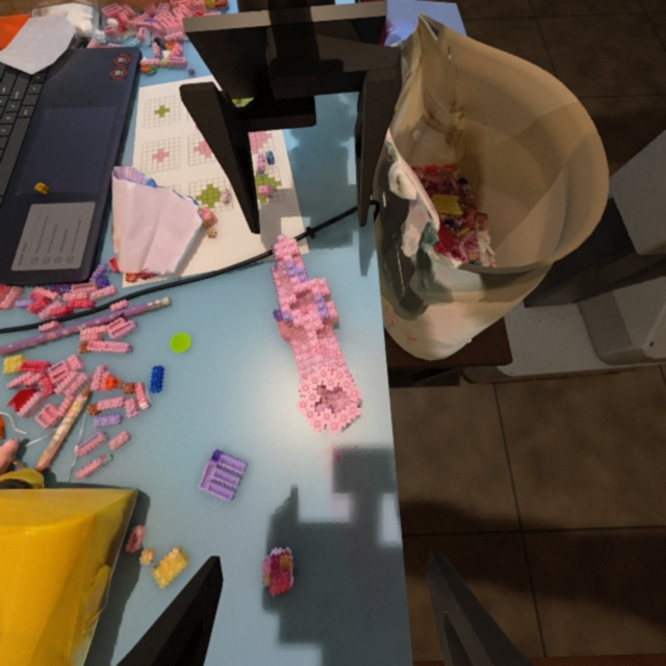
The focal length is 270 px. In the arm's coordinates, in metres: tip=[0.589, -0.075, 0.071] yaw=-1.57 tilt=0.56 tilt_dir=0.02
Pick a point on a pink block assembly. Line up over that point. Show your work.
Pink block assembly: pixel (306, 404)
Spot straight below the gripper: (331, 476)
Gap right in the image: about -0.014 m
Gap up in the image: about 0.056 m
Image right, in the arm's axes = (cos(yaw), sin(yaw)) = (cos(-1.57), sin(-1.57)) = (0.001, -1.000)
Image up, in the arm's axes = (-sin(yaw), cos(yaw)) = (1.000, 0.001)
Move = gap right * image right + gap up * image up = -0.014 * (0.001, -1.000) + 0.056 * (1.000, 0.001) = (0.056, 0.014) m
New position = tip + move = (0.589, -0.075) + (0.056, 0.014) = (0.645, -0.061) m
Length of the move = sqrt(0.056^2 + 0.014^2) = 0.058 m
Lined up already (within 0.02 m)? 0.058 >= 0.02, so no
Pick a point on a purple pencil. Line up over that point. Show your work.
Purple pencil: pixel (106, 319)
Spot straight below the gripper: (331, 476)
Gap right in the image: about -0.211 m
Gap up in the image: about 0.134 m
Image right, in the arm's axes = (cos(yaw), sin(yaw)) = (cos(-1.57), sin(-1.57)) = (0.001, -1.000)
Image up, in the arm's axes = (-sin(yaw), cos(yaw)) = (1.000, 0.001)
Move = gap right * image right + gap up * image up = -0.211 * (0.001, -1.000) + 0.134 * (1.000, 0.001) = (0.134, 0.211) m
New position = tip + move = (0.589, -0.075) + (0.134, 0.211) = (0.723, 0.136) m
Length of the move = sqrt(0.134^2 + 0.211^2) = 0.250 m
Lined up already (within 0.02 m)? 0.250 >= 0.02, so no
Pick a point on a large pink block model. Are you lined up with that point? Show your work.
Large pink block model: pixel (305, 310)
Spot straight below the gripper: (331, 476)
Gap right in the image: about -0.021 m
Gap up in the image: about 0.131 m
Image right, in the arm's axes = (cos(yaw), sin(yaw)) = (cos(-1.57), sin(-1.57)) = (0.001, -1.000)
Image up, in the arm's axes = (-sin(yaw), cos(yaw)) = (1.000, 0.001)
Move = gap right * image right + gap up * image up = -0.021 * (0.001, -1.000) + 0.131 * (1.000, 0.001) = (0.131, 0.021) m
New position = tip + move = (0.589, -0.075) + (0.131, 0.021) = (0.720, -0.054) m
Length of the move = sqrt(0.131^2 + 0.021^2) = 0.133 m
Lined up (within 0.02 m)? 0.133 >= 0.02, so no
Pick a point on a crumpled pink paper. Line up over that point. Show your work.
Crumpled pink paper: pixel (154, 212)
Spot straight below the gripper: (331, 476)
Gap right in the image: about -0.179 m
Gap up in the image: about 0.244 m
Image right, in the arm's axes = (cos(yaw), sin(yaw)) = (cos(-1.57), sin(-1.57)) = (0.001, -1.000)
Image up, in the arm's axes = (-sin(yaw), cos(yaw)) = (1.000, 0.001)
Move = gap right * image right + gap up * image up = -0.179 * (0.001, -1.000) + 0.244 * (1.000, 0.001) = (0.244, 0.179) m
New position = tip + move = (0.589, -0.075) + (0.244, 0.179) = (0.833, 0.104) m
Length of the move = sqrt(0.244^2 + 0.179^2) = 0.303 m
Lined up already (within 0.02 m)? 0.303 >= 0.02, so no
